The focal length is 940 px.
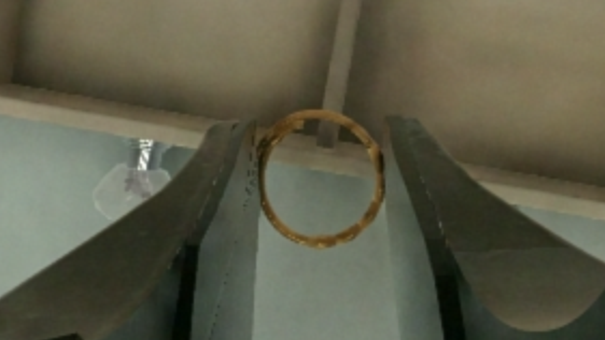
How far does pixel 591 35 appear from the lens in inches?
8.04

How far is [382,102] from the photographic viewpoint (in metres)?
0.209

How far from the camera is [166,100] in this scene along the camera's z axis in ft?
0.695

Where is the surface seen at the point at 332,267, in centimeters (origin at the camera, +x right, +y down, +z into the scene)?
(0.7, 2.2, 21.8)

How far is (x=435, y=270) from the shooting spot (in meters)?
0.085

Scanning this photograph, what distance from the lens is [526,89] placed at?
207 millimetres

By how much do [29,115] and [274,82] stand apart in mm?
53

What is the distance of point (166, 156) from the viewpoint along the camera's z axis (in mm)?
218

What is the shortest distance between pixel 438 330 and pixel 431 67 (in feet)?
0.426

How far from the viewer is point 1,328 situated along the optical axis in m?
0.073

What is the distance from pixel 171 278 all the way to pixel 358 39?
0.421 ft

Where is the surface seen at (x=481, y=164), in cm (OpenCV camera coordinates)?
(4.0, -0.1, 20.9)

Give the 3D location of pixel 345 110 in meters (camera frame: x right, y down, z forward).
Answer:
(0.010, -0.013, 0.210)

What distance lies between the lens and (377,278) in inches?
8.58

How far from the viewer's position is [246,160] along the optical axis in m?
0.136
